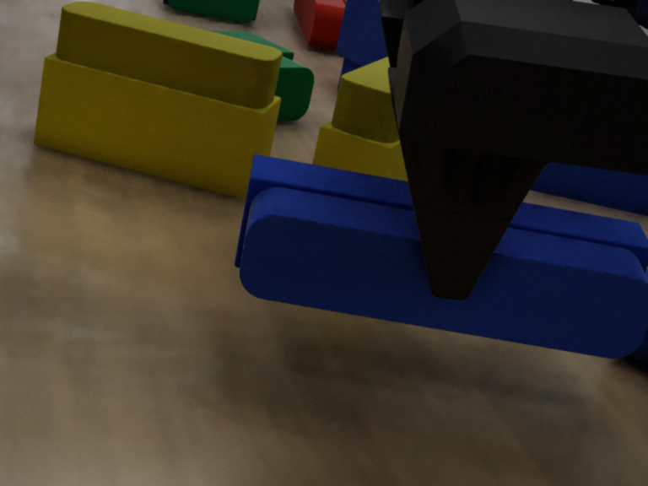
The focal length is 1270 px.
Query: What's the distance to the surface at 20,348 from the camera position (centimeters)? Format: JSON
Result: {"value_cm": 36.8}
Query: What's the distance to the yellow block near 175,74 from the camera position (centimeters)? Format: JSON
Result: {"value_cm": 51.5}
Query: What's the distance to the surface at 234,41 from the camera position (centimeters)? Format: JSON
Result: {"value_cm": 52.7}
Query: What's the distance to the surface at 363,117 from the camera position (centimeters)? Format: JSON
Result: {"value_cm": 50.6}
Query: What's the distance to the surface at 124,376 from the camera position (centimeters)? Format: JSON
Result: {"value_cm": 36.6}
Query: What's the distance to the surface at 437,123 from the camera position (centimeters)? Format: JSON
Result: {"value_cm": 28.0}
